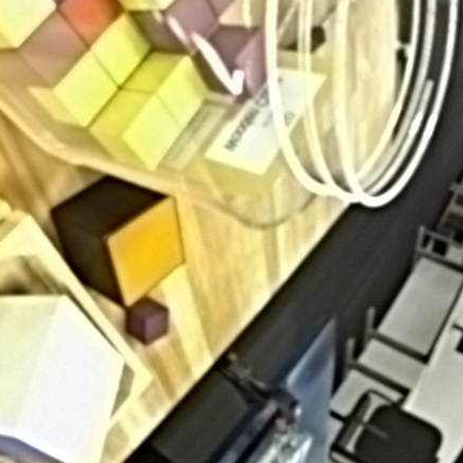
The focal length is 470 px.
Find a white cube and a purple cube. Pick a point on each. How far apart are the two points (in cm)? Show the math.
White cube: at (47, 357), depth ≈ 20.1 cm
Purple cube: at (145, 314), depth ≈ 34.5 cm
Difference in the image plane ≈ 3.5 cm
Depth difference = 34.5 - 20.1 = 14.4 cm
Total distance = √(difference in the image plane² + depth difference²) = √(3.5² + 14.4²) = 14.8 cm
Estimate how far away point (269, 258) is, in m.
0.501
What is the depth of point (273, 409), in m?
0.635
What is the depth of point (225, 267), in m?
0.440
